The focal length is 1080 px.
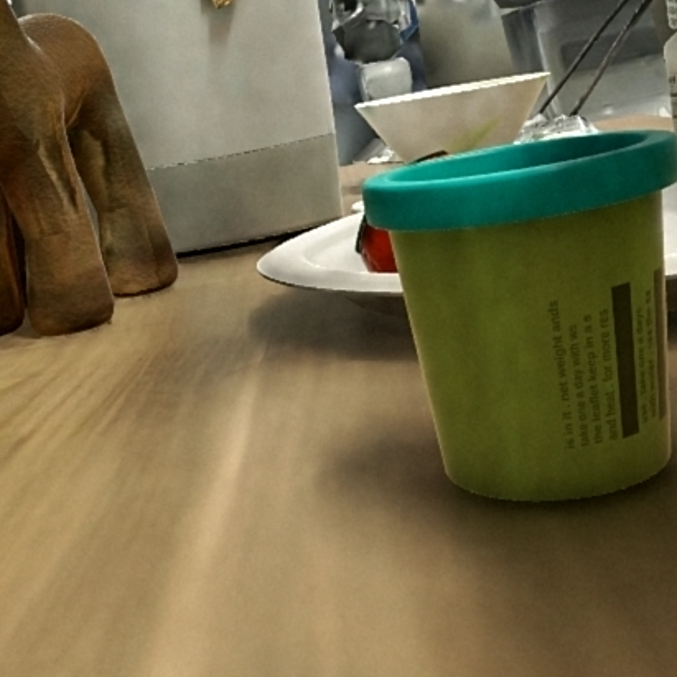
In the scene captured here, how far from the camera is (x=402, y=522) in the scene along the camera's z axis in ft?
0.597

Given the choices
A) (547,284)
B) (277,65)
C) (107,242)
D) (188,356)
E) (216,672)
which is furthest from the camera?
(277,65)

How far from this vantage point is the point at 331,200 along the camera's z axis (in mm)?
533

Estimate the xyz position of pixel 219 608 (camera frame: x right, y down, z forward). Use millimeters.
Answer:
(-18, 40, 161)

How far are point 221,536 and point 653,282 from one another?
0.270ft

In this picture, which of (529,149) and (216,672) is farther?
(529,149)

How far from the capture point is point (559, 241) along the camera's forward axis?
0.167m

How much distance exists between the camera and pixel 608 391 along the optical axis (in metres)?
0.175

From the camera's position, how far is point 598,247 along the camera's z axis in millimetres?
169

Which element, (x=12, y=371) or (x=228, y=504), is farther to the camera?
(x=12, y=371)

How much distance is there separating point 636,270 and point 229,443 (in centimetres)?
10.0

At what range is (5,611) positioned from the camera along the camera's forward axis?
0.558ft

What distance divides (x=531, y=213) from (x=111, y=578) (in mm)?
88

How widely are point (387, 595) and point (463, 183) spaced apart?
0.200 ft

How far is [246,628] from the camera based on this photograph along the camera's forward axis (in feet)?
0.505

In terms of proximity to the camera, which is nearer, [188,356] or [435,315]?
[435,315]

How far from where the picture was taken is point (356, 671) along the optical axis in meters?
0.139

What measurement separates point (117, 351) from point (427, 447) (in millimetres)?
160

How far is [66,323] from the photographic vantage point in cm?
38.7

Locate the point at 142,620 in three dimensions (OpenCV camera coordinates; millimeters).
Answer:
(-29, 42, 161)

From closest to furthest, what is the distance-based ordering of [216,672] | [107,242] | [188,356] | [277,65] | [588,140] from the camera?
[216,672]
[588,140]
[188,356]
[107,242]
[277,65]

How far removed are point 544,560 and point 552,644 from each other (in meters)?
0.023

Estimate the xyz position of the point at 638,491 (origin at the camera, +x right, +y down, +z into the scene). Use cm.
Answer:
(4.7, 2.4, 18.1)
